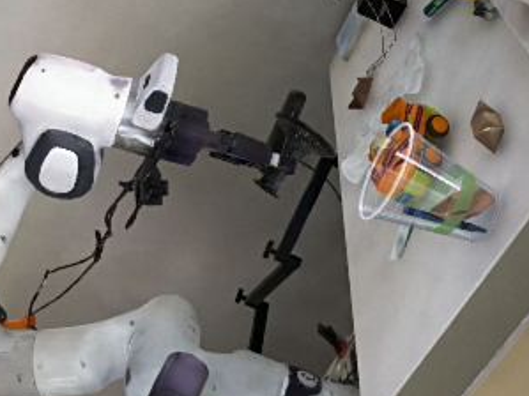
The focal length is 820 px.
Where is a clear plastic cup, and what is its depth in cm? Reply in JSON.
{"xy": [414, 182], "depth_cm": 72.6}
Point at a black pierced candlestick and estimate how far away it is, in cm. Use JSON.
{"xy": [291, 142], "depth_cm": 104.4}
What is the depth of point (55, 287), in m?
2.192
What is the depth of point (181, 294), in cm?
217.8
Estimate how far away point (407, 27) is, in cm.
131.3
